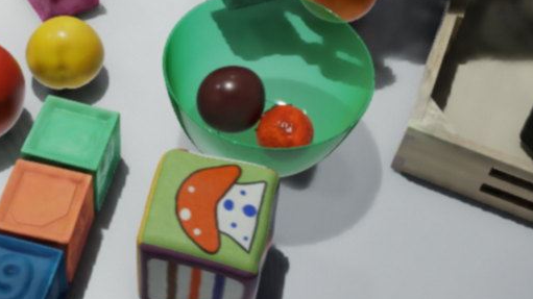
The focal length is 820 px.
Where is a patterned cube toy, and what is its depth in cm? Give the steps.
Pixel: (206, 226)
Edges: (141, 221), (269, 248)
Apparent size = sqrt((269 - 141)^2 + (248 - 221)^2) = 131 px
Physical size ≈ 8.7 cm
Distance from the camera = focal length * physical size / apparent size = 820 * 8.7 / 131 = 54.5 cm
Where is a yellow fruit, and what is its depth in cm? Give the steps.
Pixel: (80, 49)
Edges: (37, 80), (91, 27)
Apparent size = sqrt((91 - 37)^2 + (80 - 27)^2) = 76 px
Physical size ≈ 5.9 cm
Distance from the camera = focal length * physical size / apparent size = 820 * 5.9 / 76 = 63.7 cm
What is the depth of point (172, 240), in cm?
49.4
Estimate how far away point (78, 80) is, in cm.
64.0
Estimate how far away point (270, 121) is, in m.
0.61
